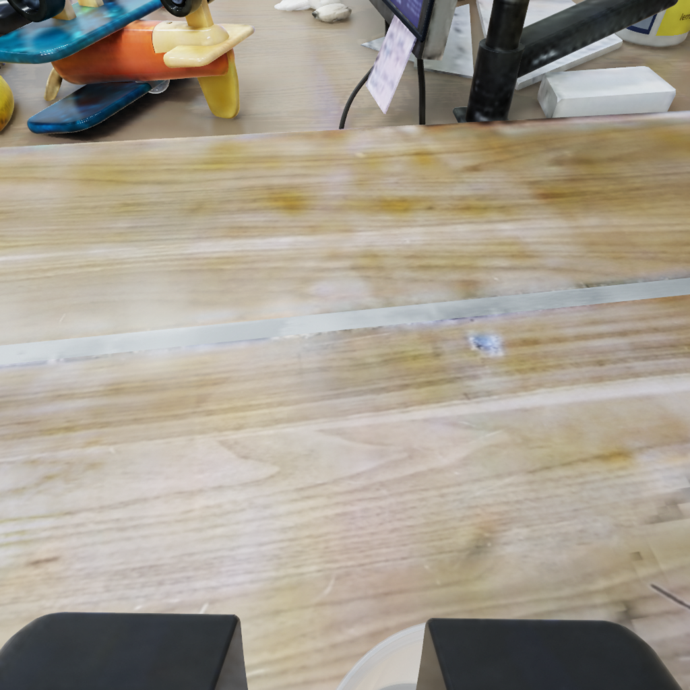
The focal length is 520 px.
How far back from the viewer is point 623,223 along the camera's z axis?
427 mm

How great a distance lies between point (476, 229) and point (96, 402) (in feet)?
1.004

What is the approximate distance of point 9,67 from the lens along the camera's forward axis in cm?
69.9

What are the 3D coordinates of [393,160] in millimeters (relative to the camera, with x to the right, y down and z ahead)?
(46, -173, 486)

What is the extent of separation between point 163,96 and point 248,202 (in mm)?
320

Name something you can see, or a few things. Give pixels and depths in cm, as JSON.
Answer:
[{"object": "toy airplane", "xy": [122, 43], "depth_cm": 57.1}]

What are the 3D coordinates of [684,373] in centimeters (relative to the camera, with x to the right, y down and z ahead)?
(21.5, 1.8, 32.7)

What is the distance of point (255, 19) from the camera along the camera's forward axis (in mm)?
828

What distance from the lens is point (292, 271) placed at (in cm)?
38.4

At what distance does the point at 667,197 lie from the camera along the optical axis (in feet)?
1.482

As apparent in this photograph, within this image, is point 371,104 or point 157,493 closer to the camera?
point 157,493

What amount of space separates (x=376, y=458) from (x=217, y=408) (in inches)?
3.86

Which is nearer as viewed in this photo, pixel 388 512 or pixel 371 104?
pixel 388 512

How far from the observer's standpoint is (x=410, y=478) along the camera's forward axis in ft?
0.913

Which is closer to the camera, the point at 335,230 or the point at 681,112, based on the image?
the point at 335,230

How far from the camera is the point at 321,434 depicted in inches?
11.62

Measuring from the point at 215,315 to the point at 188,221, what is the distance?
11.2cm

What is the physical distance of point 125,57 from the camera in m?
0.581
